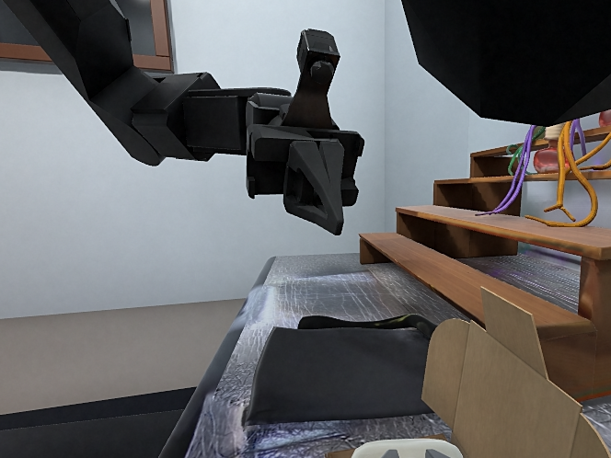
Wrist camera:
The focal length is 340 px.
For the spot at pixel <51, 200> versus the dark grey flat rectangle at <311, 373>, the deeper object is the spot at pixel <51, 200>.
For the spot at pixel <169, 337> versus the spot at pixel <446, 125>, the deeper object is the spot at pixel <169, 337>.
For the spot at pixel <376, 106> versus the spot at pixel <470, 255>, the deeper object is the spot at pixel <376, 106>.
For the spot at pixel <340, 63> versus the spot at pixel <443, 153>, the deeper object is the spot at pixel <340, 63>.
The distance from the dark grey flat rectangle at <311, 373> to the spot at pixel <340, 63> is 162.2cm.
